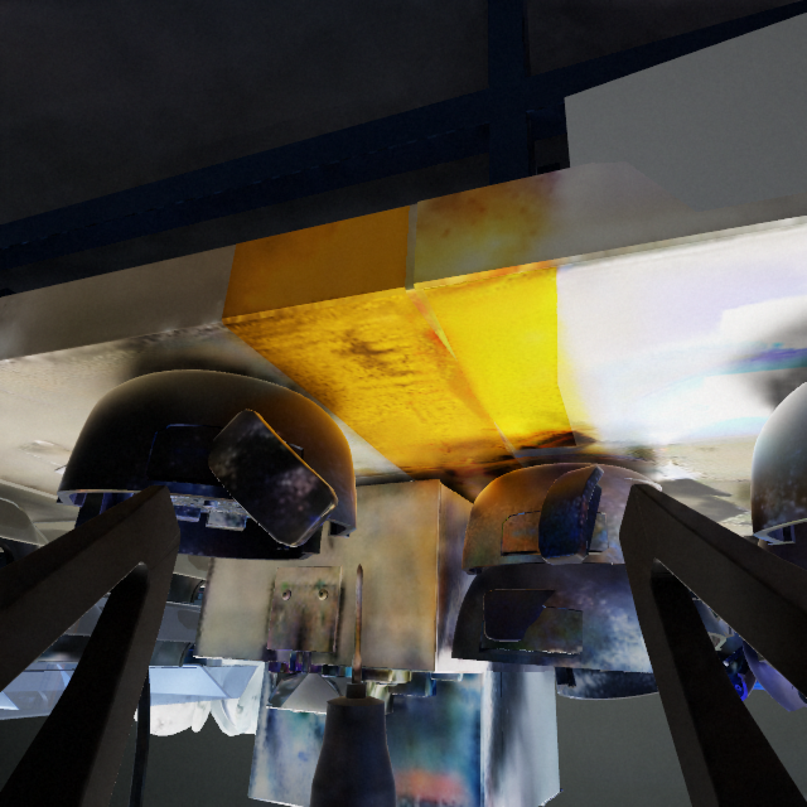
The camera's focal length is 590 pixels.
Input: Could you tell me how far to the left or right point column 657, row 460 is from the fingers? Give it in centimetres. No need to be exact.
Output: right by 10 cm
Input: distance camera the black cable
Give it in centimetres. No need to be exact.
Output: 24 cm
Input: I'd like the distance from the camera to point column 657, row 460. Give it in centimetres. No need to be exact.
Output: 23 cm
